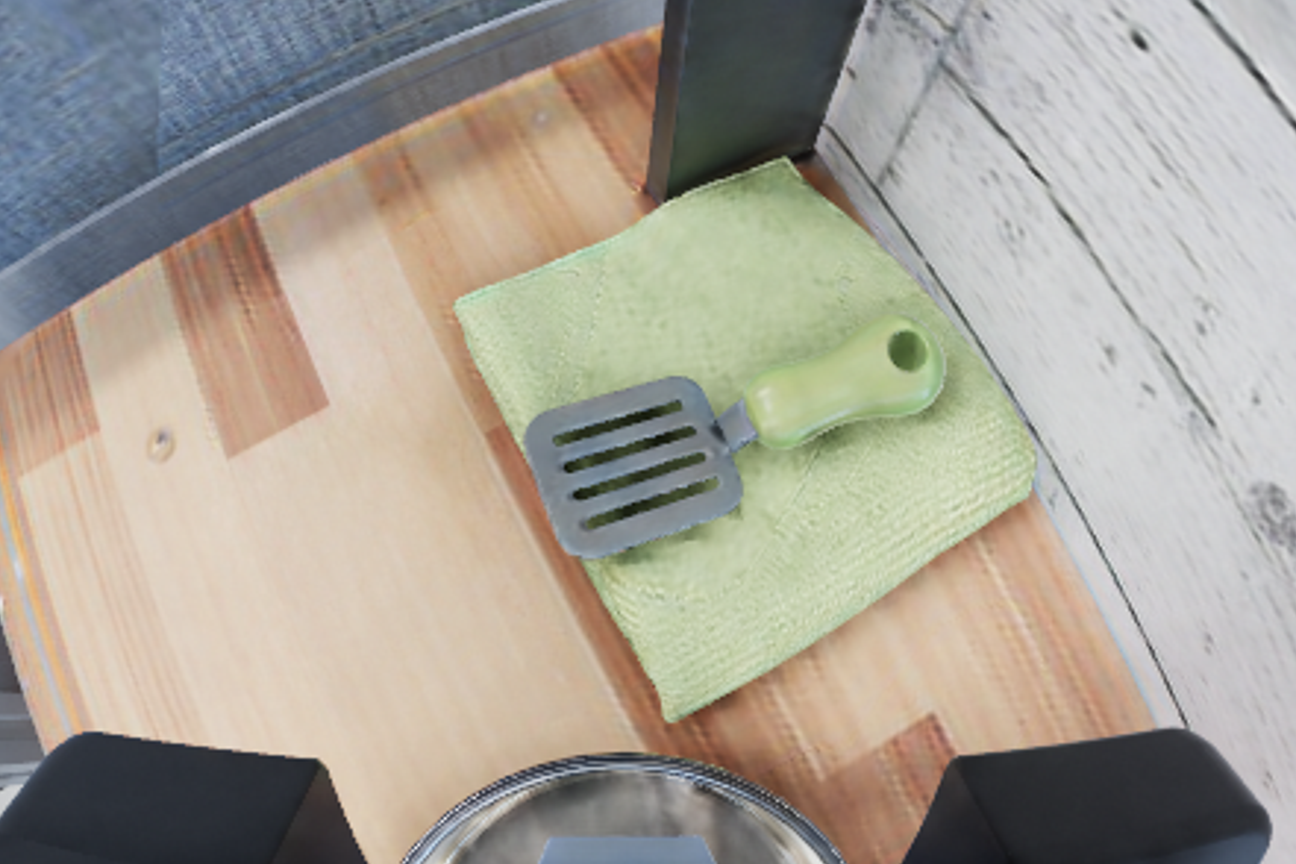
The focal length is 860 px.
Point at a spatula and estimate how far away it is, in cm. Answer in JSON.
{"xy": [827, 401], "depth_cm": 17.6}
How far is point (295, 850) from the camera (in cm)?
4.1
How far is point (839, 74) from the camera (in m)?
0.19
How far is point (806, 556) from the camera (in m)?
0.18
